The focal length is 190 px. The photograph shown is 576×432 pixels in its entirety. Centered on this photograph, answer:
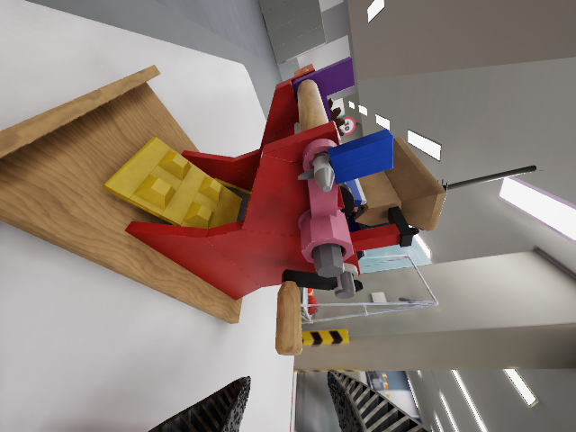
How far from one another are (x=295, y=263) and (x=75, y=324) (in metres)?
0.16

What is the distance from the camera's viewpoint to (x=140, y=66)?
8.48 inches

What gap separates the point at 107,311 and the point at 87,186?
9.0 cm

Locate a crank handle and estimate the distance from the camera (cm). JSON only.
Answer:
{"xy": [286, 341], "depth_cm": 13.2}

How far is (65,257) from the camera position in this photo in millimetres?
124

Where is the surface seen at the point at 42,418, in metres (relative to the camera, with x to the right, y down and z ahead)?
(-0.131, 0.108, 0.102)

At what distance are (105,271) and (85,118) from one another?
11.3 cm

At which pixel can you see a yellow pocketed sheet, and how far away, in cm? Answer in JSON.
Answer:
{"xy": [191, 203], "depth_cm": 18.6}

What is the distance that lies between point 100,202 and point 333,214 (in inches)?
6.42

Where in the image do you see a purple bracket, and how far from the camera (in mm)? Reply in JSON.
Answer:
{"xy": [339, 76], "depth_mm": 166}

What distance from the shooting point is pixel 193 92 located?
11.76 inches

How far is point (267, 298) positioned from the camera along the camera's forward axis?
38.0 centimetres

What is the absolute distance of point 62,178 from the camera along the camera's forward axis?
12.1 cm

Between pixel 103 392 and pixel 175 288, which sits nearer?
pixel 103 392

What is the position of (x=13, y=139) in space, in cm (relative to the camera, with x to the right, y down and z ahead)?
(-13.1, -3.7, 9.2)

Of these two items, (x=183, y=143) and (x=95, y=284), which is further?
(x=183, y=143)

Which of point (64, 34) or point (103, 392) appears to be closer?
point (103, 392)

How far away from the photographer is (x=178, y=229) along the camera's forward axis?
155 mm

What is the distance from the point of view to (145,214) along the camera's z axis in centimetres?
16.6

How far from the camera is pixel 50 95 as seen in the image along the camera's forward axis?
0.14 meters
